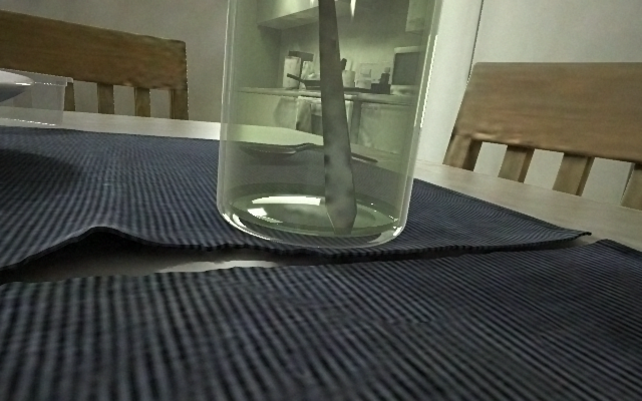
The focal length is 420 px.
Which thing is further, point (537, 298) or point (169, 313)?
point (537, 298)

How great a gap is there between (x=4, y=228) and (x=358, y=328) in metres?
0.11

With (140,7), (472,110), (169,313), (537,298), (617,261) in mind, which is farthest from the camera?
(140,7)

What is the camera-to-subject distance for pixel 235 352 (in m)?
0.08

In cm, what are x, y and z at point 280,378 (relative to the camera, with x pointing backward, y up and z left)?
(-7.6, -3.2, 0.7)

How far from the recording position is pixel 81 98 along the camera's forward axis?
4.398ft

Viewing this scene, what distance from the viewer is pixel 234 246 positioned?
5.38 inches

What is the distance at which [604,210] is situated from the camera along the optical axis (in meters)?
0.31

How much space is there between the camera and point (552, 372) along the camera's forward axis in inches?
3.44

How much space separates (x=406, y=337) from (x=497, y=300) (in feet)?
0.13

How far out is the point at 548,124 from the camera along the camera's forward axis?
0.46 metres

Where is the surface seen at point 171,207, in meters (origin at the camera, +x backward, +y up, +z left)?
(-0.177, -0.003, 0.063)

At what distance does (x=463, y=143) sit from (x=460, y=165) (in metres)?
0.03

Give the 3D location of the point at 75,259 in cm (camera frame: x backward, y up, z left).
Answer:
(-12.2, -1.7, 7.1)

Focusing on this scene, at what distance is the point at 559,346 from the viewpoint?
0.10 meters

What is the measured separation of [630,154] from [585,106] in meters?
0.07

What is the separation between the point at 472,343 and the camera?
9.5 cm

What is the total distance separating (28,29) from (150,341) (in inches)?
32.00

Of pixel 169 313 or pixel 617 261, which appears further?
pixel 617 261

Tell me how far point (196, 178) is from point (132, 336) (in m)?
0.16

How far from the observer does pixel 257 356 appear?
8.2 cm

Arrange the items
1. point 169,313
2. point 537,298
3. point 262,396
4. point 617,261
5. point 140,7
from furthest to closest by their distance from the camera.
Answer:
point 140,7, point 617,261, point 537,298, point 169,313, point 262,396
